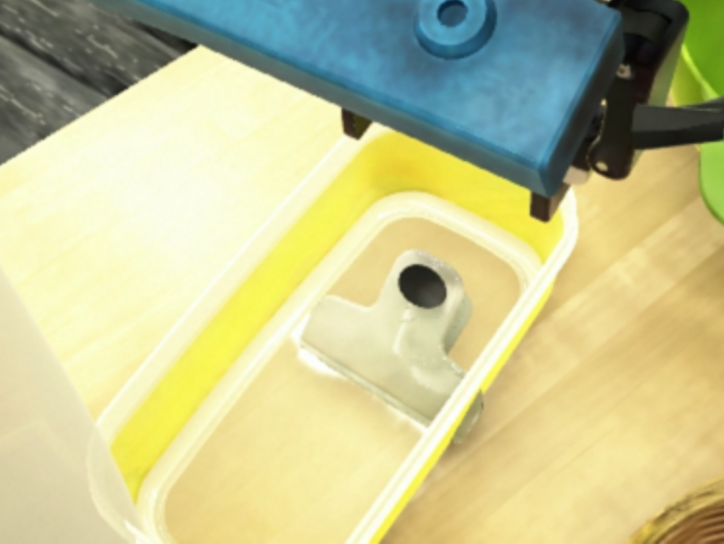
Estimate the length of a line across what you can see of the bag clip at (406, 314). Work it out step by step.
Physical size ≈ 6.9 cm
Edge pixels: (361, 388), (440, 260)
Size in pixels = √((440 - 361)² + (388 - 260)²) = 150 px
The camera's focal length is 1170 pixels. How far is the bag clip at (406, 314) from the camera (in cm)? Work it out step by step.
Distance = focal length × physical size / size in pixels = 1170 × 6.9 / 150 = 53.8 cm
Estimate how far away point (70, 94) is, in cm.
195.5
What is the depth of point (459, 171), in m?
0.570
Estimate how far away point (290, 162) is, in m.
0.623
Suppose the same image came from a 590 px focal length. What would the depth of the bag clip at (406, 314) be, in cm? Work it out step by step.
Distance = focal length × physical size / size in pixels = 590 × 6.9 / 150 = 27.1 cm
